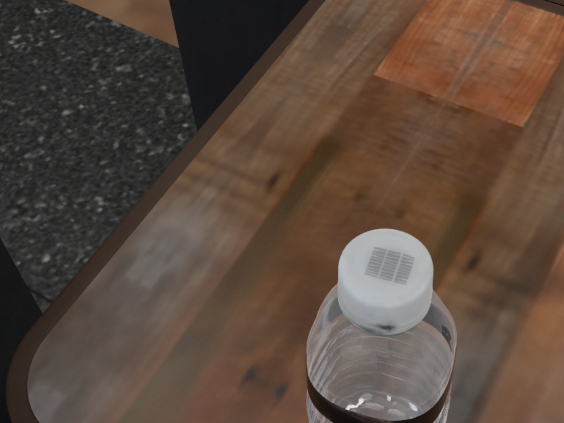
From the camera, how far is point (425,100) (inches)? Round it.
22 in
From the camera, how far is point (61,362) (inches)? Round it.
18 in
From the camera, how far is point (67,301) (inches)? Round it.
19 in
From the camera, how far is point (273,103) (inches)? Round it.
22 in
From the camera, how far is point (490,358) (inches)? Round it.
17 in
From the camera, how far is point (17,222) (inches)? Round it.
55 in
